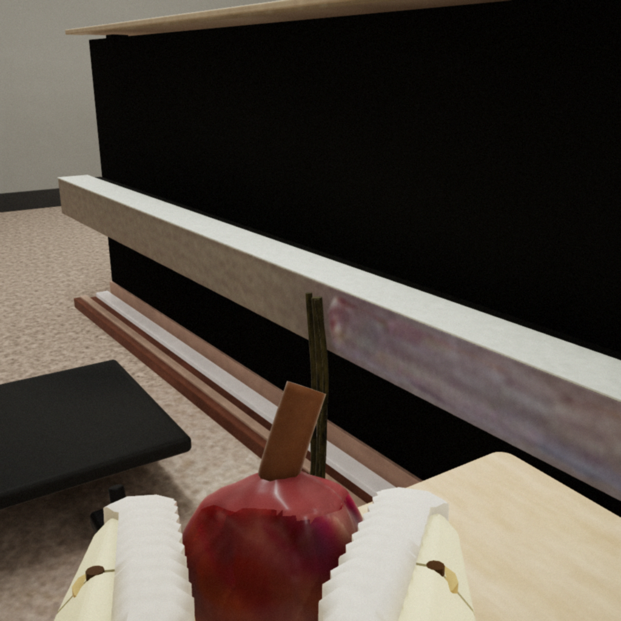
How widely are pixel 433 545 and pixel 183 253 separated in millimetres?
1349

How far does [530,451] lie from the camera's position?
78.2 cm

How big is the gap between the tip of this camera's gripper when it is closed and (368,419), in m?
1.096

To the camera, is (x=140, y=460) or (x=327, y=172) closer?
(x=140, y=460)

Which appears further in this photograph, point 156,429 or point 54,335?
point 54,335

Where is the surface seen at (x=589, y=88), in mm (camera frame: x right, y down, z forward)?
(323, -257, 782)

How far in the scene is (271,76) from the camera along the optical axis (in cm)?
128.5

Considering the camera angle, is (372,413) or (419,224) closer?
(419,224)

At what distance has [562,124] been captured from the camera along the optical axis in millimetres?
818

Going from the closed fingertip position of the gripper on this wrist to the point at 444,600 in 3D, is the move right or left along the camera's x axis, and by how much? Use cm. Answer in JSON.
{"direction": "right", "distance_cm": 3.0}

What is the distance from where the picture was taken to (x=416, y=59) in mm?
985

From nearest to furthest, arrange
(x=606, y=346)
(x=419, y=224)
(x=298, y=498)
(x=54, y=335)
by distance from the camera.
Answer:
(x=298, y=498) → (x=606, y=346) → (x=419, y=224) → (x=54, y=335)

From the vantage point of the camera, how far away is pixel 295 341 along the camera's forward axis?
1.399m

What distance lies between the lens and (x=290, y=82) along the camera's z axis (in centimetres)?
124.2

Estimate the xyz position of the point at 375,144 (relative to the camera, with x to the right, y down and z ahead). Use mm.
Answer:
(104, -268, 1091)

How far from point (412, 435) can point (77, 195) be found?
4.163ft

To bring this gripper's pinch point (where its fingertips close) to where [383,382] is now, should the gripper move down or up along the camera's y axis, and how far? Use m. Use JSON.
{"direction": "down", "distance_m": 0.068}

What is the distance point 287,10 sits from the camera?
1.142 metres

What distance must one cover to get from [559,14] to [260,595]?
82.7 centimetres

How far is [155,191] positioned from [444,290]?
1048 mm

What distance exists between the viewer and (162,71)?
1652 mm

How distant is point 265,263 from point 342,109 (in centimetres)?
29.1

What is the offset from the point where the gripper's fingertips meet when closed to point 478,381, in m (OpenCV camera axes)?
(0.213, 0.028, 0.657)

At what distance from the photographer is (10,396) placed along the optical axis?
1.279m

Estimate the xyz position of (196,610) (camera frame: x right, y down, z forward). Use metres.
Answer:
(-0.025, 0.067, 0.151)

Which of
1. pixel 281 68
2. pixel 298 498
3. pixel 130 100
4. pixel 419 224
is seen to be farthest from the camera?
pixel 130 100

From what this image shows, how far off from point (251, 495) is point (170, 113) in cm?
163.2
